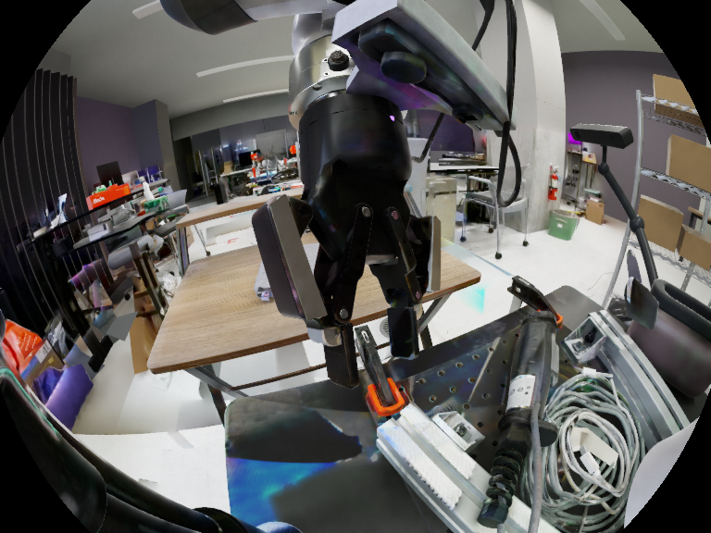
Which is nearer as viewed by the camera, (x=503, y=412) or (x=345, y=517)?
(x=345, y=517)

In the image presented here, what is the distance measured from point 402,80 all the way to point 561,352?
0.34 meters

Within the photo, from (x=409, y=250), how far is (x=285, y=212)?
8.7 cm

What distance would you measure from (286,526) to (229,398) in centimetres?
110.9

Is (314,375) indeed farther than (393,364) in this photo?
Yes

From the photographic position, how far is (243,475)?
6.69 inches

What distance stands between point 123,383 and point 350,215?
177.5cm

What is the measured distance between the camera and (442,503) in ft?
0.36

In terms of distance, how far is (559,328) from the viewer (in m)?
0.28

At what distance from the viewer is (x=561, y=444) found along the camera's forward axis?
13.5 cm

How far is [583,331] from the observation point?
9.48 inches

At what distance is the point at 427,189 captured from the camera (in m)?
1.47

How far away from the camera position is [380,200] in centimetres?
16.1

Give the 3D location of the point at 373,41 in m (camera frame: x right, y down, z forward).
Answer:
(0.007, -0.091, 0.076)

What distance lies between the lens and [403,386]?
0.25m

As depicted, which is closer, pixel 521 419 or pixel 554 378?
pixel 521 419

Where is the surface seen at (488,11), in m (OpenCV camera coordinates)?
(0.090, -0.174, 0.097)
